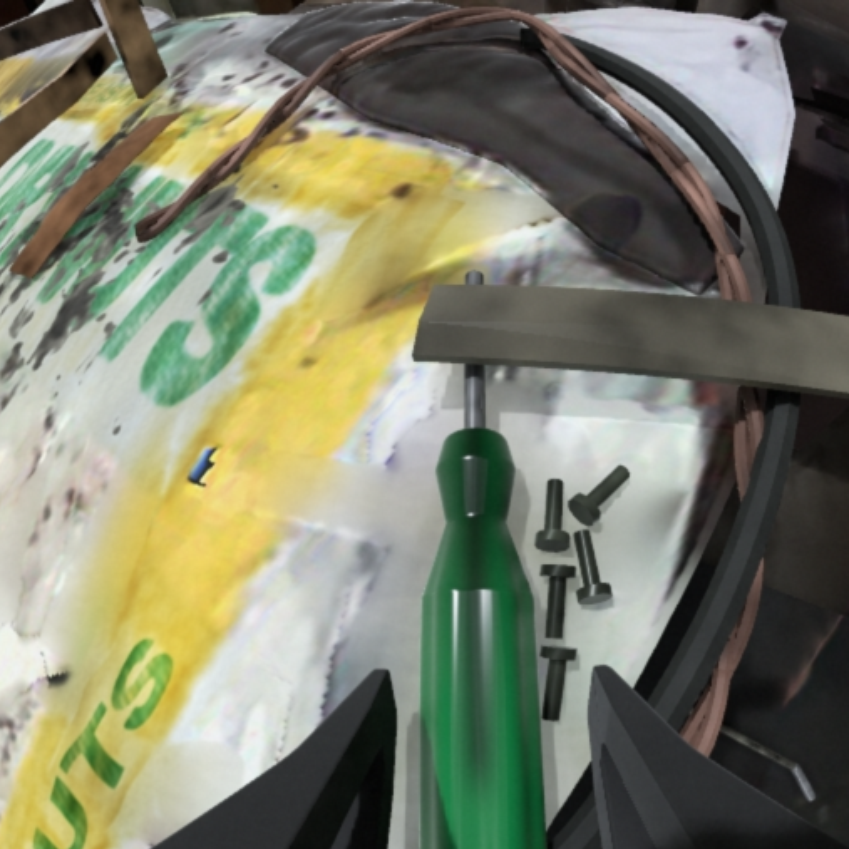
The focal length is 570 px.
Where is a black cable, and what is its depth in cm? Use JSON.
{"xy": [729, 570], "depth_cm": 12.1}
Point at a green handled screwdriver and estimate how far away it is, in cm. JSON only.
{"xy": [481, 821], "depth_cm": 9.1}
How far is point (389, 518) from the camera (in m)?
0.133
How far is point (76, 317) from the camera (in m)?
0.157
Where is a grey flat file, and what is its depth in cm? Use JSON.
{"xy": [809, 359], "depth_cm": 12.5}
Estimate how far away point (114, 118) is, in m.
0.202
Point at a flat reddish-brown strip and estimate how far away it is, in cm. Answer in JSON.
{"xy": [82, 186], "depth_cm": 16.9}
